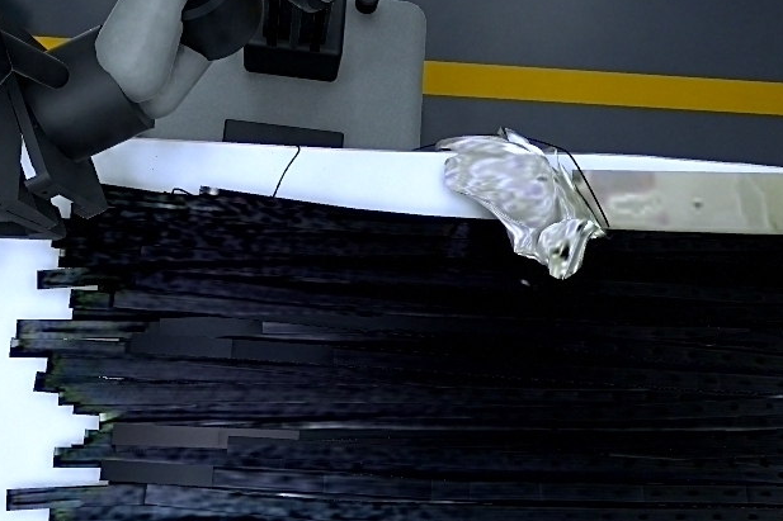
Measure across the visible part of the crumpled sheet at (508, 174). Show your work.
True size: about 12.1 cm
Endpoints: (468, 135), (584, 247)
Apparent size = sqrt((584 - 468)^2 + (247 - 135)^2) = 161 px
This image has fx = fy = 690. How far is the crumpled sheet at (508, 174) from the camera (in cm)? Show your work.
Depth = focal length * true size / apparent size = 690 * 12.1 / 161 = 51.9 cm
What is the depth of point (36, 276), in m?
0.484
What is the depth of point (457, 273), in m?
0.501
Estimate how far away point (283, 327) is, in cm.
48.5
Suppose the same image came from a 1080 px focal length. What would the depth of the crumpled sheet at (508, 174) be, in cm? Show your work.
Depth = focal length * true size / apparent size = 1080 * 12.1 / 161 = 81.2 cm
